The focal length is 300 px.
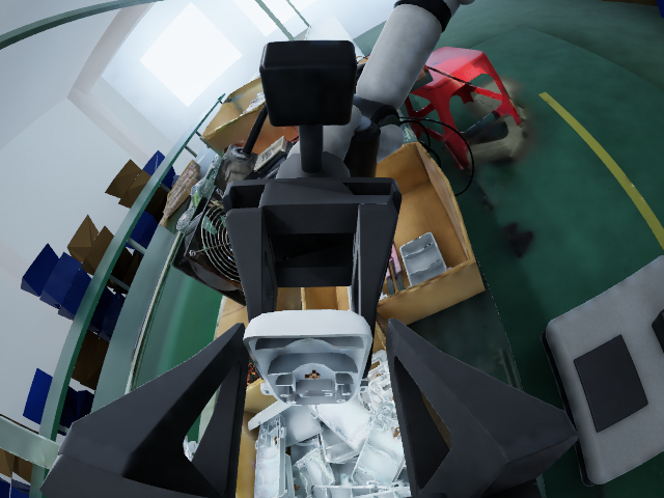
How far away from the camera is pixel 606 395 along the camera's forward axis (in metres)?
0.436

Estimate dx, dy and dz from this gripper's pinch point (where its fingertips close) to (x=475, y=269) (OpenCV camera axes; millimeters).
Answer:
(127, -16, 122)

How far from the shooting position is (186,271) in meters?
0.347

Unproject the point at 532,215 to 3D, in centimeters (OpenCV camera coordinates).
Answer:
(80.5, -13.5, 102.9)

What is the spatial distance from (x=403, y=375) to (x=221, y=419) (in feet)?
0.212

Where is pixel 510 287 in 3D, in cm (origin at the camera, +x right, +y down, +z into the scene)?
(63.5, 13.8, 94.3)

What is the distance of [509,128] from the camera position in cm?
134.7

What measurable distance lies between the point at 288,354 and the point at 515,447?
103mm

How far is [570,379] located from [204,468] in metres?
0.809

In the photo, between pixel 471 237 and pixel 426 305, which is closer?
pixel 426 305

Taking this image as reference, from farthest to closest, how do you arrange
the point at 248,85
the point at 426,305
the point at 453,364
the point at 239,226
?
1. the point at 248,85
2. the point at 426,305
3. the point at 239,226
4. the point at 453,364

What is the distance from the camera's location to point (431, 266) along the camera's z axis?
0.317m

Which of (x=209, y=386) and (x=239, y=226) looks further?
(x=239, y=226)

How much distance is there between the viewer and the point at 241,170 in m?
0.531

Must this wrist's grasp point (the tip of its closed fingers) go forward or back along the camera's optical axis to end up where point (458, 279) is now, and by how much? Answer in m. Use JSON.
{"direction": "forward", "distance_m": 0.131}

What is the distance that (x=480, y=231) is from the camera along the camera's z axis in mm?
1148

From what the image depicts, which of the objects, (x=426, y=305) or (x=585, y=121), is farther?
(x=585, y=121)

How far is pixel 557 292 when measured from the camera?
0.821 m

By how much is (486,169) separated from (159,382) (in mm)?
1530

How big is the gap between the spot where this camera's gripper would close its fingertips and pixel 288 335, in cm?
2.3

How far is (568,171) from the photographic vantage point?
1.007m

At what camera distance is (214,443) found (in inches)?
3.16

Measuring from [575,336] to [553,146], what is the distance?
991 mm

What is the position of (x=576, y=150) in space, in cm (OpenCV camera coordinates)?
(111.6, -44.8, 102.0)

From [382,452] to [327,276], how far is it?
16.0 cm

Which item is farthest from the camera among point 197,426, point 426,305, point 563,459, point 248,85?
point 248,85

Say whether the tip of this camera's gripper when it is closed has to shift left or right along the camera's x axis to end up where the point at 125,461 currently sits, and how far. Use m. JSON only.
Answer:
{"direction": "left", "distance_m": 0.028}
